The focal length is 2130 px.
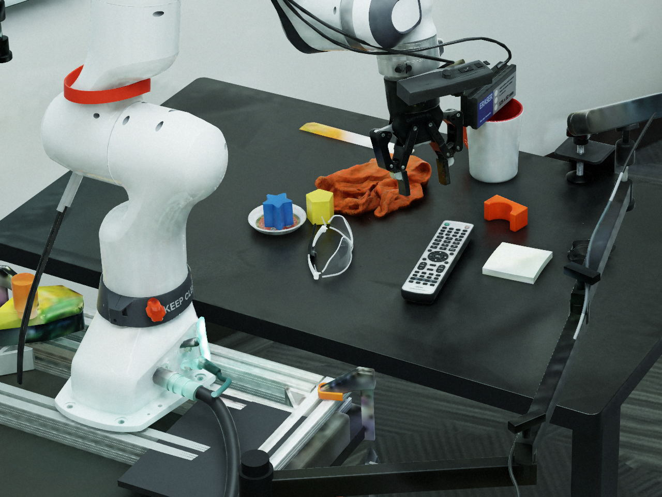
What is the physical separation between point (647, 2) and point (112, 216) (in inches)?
94.34

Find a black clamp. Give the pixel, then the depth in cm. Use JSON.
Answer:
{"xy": [570, 149], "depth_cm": 324.3}

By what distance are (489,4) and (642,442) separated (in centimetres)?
102.7

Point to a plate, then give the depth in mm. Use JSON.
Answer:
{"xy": [255, 221], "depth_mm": 3167}

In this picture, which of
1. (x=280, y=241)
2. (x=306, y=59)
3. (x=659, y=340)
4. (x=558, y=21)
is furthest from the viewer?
(x=558, y=21)

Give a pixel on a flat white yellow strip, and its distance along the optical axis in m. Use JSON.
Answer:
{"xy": [365, 142], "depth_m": 3.373}

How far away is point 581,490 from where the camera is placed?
123.99 inches

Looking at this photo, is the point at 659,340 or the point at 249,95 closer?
the point at 659,340

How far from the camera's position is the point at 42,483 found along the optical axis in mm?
2700

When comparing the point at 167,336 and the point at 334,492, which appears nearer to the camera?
the point at 334,492

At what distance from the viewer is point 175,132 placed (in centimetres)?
259.6

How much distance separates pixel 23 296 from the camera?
112.27 inches

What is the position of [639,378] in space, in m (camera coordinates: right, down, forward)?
(0.410, 0.172, 2.832)

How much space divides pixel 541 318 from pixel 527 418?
1.923ft

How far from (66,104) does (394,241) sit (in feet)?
2.13

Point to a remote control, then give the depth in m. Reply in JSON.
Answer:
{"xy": [425, 269], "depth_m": 3.005}

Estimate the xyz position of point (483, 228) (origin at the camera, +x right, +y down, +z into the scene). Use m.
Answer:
(0.225, -0.030, 3.139)

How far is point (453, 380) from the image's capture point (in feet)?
9.24

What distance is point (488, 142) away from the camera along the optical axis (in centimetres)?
321.0

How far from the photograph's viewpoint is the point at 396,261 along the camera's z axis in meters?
3.07

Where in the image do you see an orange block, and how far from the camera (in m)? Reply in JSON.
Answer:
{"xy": [501, 212], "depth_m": 3.150}

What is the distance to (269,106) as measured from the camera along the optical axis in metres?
3.50
